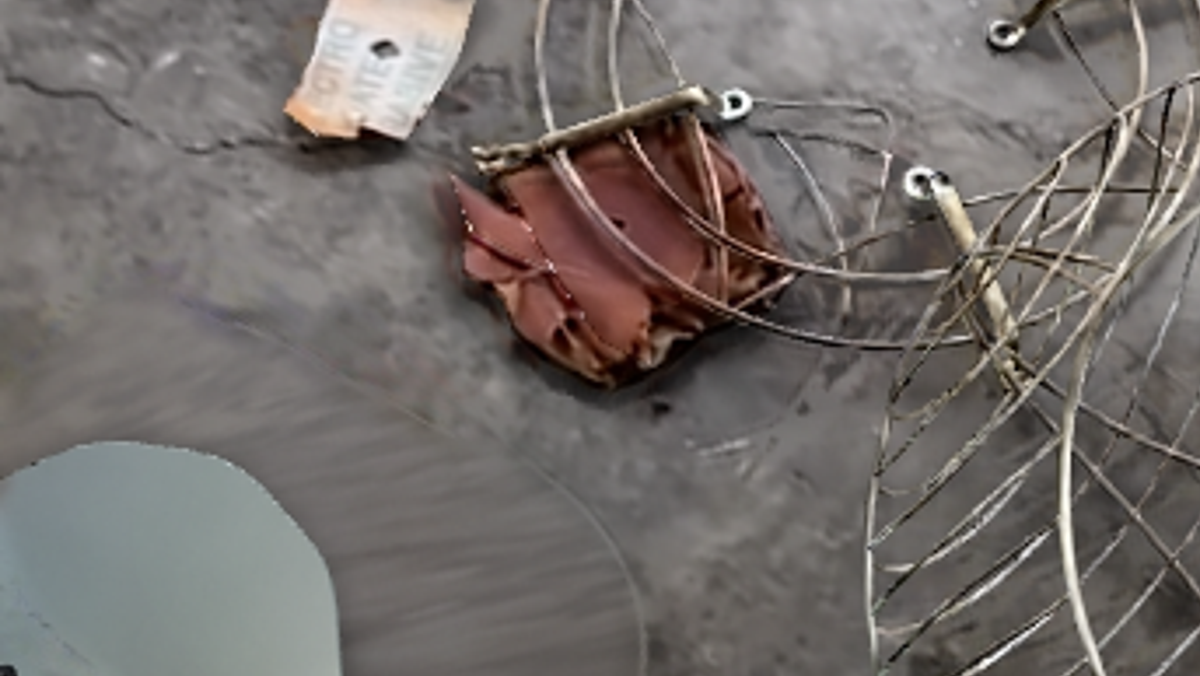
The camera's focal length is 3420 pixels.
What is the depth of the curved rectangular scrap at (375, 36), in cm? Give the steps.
True size ≈ 5.1 cm
Opposite edges: (322, 15), (454, 67)
Size in pixels = √((454 − 322)² + (67 − 15)²) = 142 px
Distance = focal length × true size / size in pixels = 3420 × 5.1 / 142 = 122.8 cm
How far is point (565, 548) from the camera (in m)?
1.08
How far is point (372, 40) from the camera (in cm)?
117.9
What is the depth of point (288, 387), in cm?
110.7
